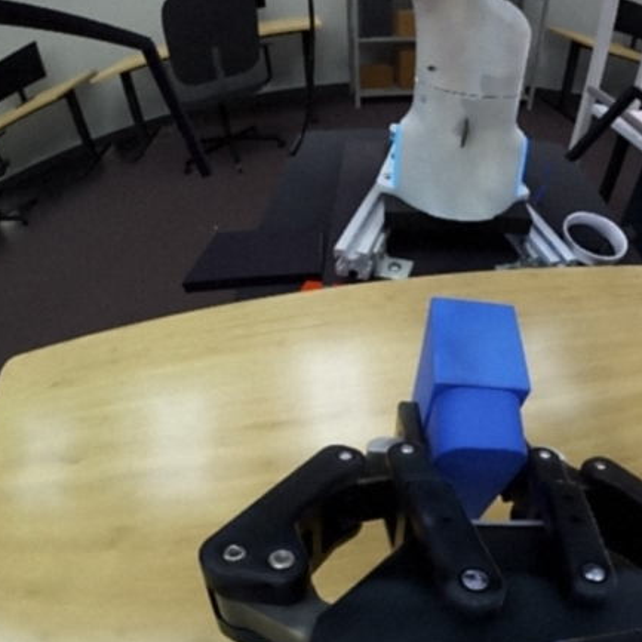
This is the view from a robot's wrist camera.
Query: Which one is farther, camera-wise: the large blue block at pixel [470, 372] or the spot at [574, 632]?
Result: large blue block at pixel [470, 372]
Query: How much distance separates the camera from the spot at [583, 592]? Report lengths in millimetres.
Result: 53
Query: Compare the depth of the spot at [484, 85] and the spot at [291, 249]; which is closer to the camera?
Result: spot at [484, 85]
Query: How far into the scene is the spot at [74, 346], counting from the camera? Report lengths in millimetres.
Result: 375
